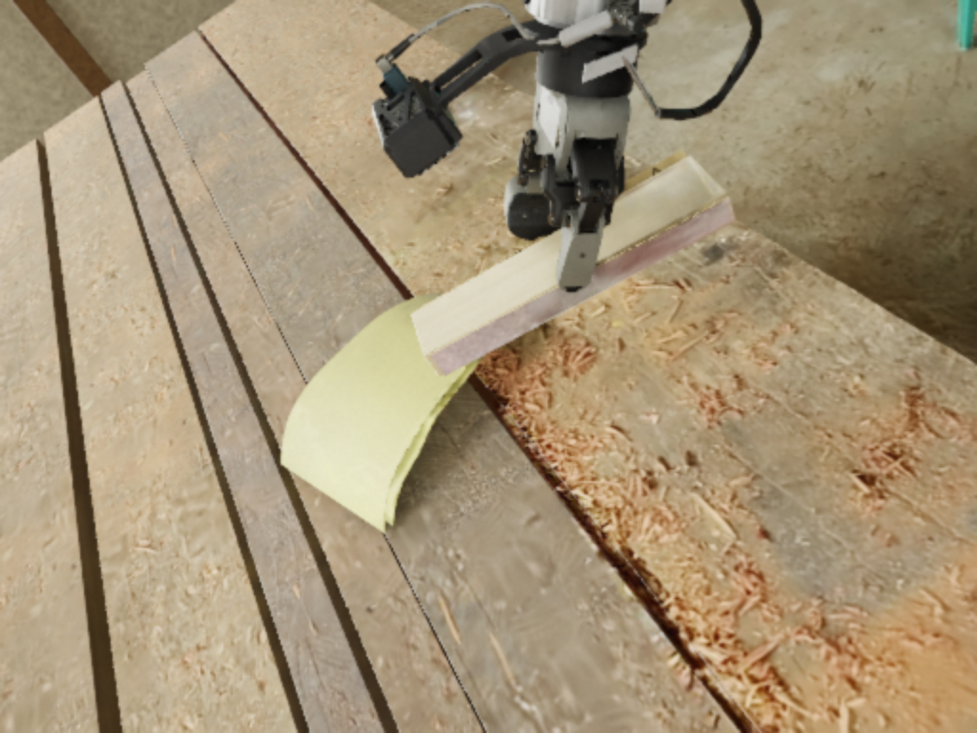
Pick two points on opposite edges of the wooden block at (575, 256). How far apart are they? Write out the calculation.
Actual size: about 21.4 cm
Edges: (419, 342), (715, 181)
Size in the image = sqrt((715 - 419)^2 + (342 - 181)^2) = 337 px
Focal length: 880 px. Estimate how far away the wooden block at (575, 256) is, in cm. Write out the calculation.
Distance from the camera = focal length * actual size / size in the image = 880 * 21.4 / 337 = 55.9 cm
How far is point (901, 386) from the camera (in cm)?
54.1
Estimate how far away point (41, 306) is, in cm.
115.4
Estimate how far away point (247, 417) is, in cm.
80.8
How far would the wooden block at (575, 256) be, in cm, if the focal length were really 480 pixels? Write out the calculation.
Distance from the camera = focal length * actual size / size in the image = 480 * 21.4 / 337 = 30.5 cm
